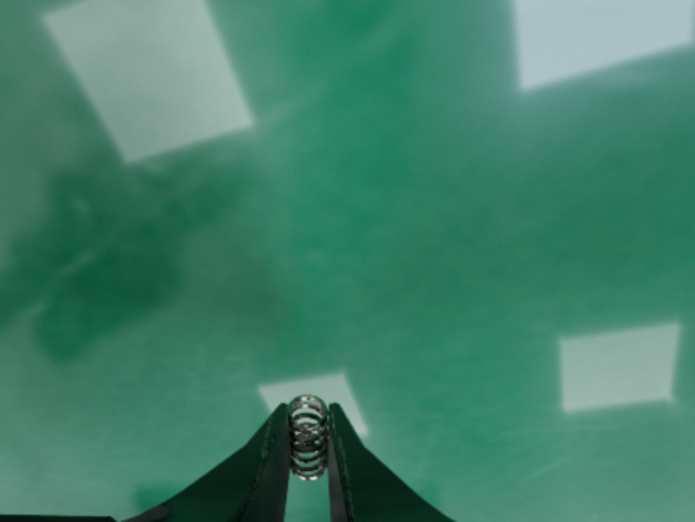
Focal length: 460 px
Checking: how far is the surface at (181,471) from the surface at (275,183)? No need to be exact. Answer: Around 19 cm.
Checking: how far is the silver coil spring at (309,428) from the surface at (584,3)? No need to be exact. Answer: Around 13 cm.
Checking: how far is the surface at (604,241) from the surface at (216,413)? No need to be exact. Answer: Around 18 cm.
